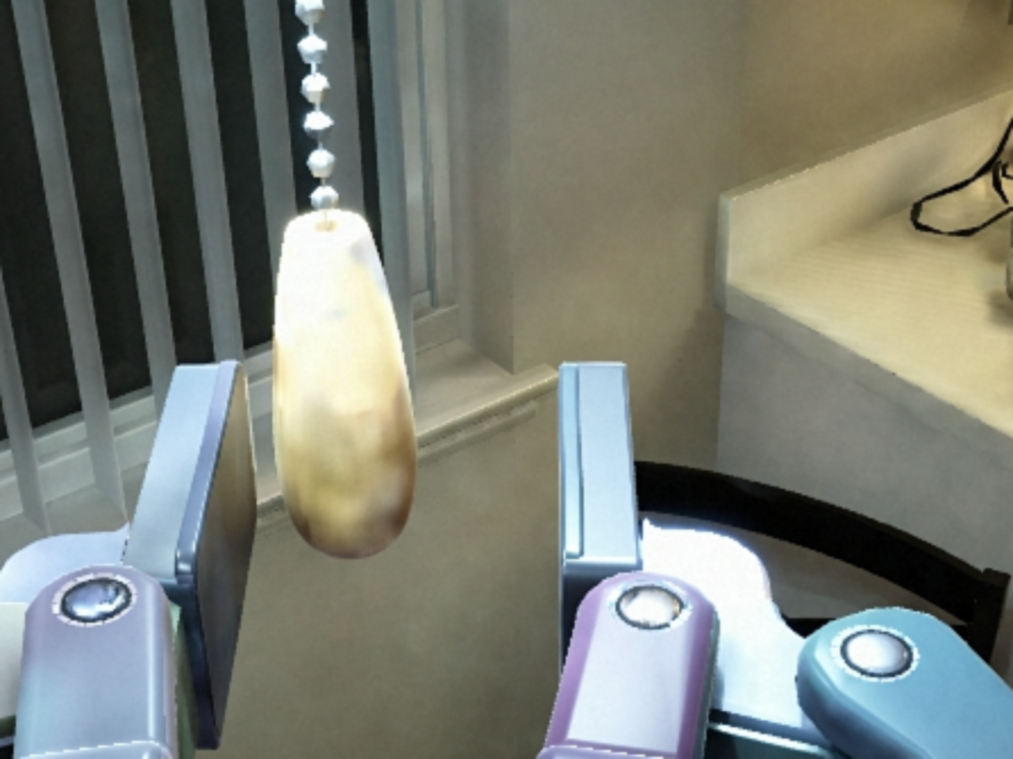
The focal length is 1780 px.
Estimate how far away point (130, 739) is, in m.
0.134
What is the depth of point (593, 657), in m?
0.143
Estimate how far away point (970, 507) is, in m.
1.957
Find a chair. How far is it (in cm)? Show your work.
Position in the image: (959, 598)
Endpoints: (640, 461), (1001, 620)
Apparent size = √((1001 − 640)² + (620 − 461)²) = 394 px
Physical size ≈ 39.9 cm
Distance from the camera = focal length × physical size / apparent size = 1780 × 39.9 / 394 = 180.3 cm
